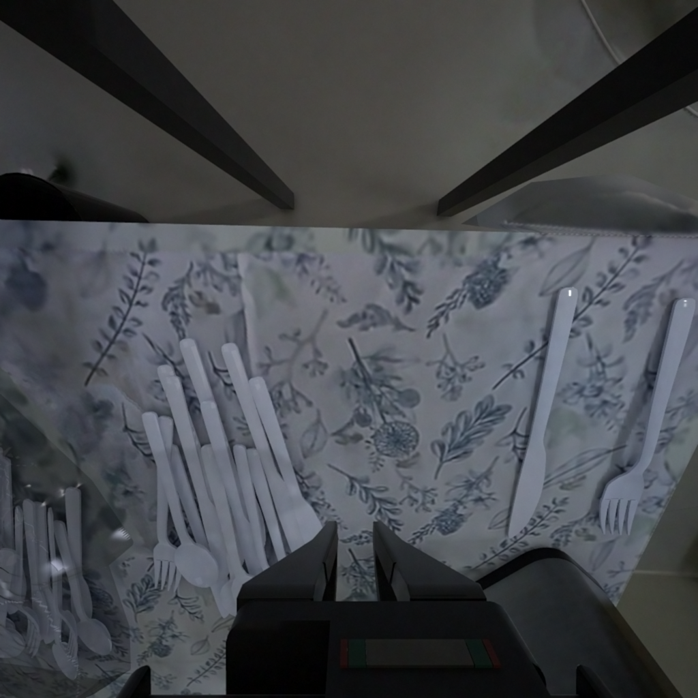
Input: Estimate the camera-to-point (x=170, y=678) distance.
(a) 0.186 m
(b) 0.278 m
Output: (b) 0.278 m
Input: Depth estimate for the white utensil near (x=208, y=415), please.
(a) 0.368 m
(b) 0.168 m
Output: (b) 0.168 m
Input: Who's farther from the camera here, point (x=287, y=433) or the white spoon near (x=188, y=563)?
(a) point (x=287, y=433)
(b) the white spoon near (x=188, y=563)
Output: (b) the white spoon near (x=188, y=563)
